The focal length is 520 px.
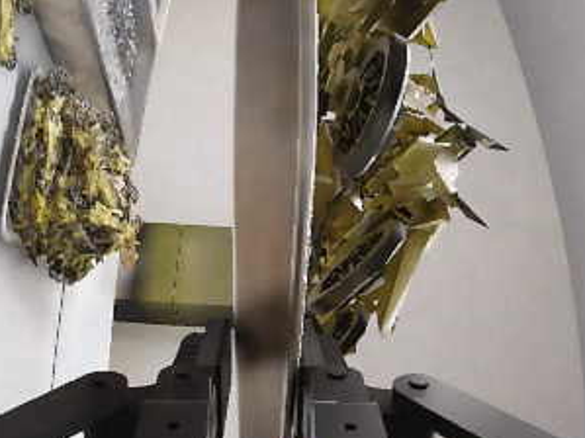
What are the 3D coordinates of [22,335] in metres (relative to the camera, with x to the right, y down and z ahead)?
(-0.394, 0.169, 0.673)

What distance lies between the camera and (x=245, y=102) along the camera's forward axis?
11.9cm

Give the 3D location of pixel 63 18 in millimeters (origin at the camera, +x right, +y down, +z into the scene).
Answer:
(-321, -286, 647)

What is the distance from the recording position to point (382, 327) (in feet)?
0.557

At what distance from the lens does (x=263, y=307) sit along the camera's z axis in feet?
0.453

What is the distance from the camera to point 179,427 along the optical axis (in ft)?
0.266

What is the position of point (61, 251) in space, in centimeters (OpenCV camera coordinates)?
(-35.7, 4.9, 74.6)

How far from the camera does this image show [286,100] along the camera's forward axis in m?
0.112

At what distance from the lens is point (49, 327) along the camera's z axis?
79.2 cm

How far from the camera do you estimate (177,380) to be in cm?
10.8

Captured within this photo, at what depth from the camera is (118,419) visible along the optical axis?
101 millimetres

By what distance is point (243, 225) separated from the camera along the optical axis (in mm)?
130
